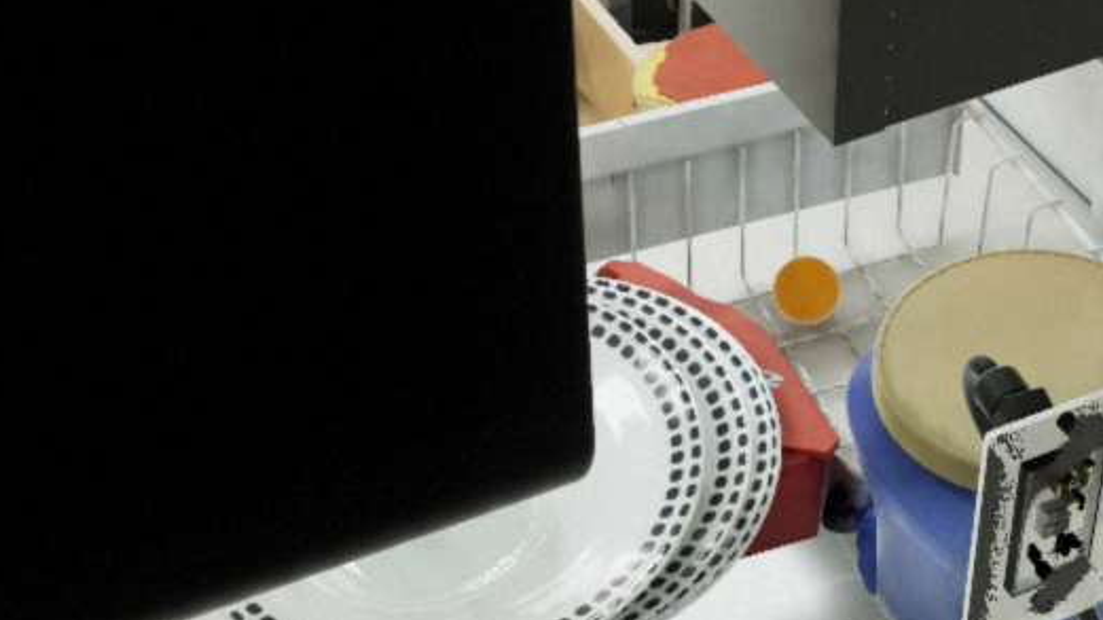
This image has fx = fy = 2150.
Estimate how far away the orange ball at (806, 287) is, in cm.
125.1
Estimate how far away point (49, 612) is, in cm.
62.7
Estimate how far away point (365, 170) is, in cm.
57.4
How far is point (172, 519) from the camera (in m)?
0.62
